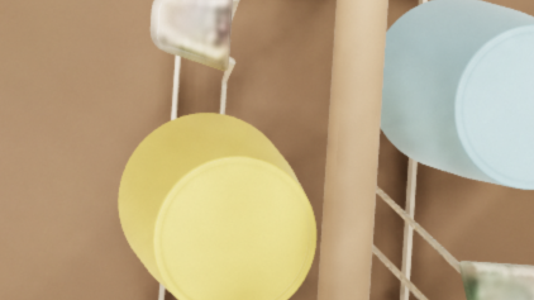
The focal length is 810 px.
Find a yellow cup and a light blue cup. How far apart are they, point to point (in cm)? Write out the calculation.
Yellow cup: at (206, 170), depth ≈ 25.6 cm
Light blue cup: at (452, 74), depth ≈ 26.4 cm
Gap across the image ≈ 8.6 cm
Depth gap = 26.4 - 25.6 = 0.8 cm
Straight-line distance = √(gap across the image² + depth gap²) = √(8.6² + 0.8²) = 8.6 cm
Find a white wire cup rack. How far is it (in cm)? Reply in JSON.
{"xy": [208, 14], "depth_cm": 26.8}
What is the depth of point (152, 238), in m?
0.255
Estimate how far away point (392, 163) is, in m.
0.416
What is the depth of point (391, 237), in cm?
41.5
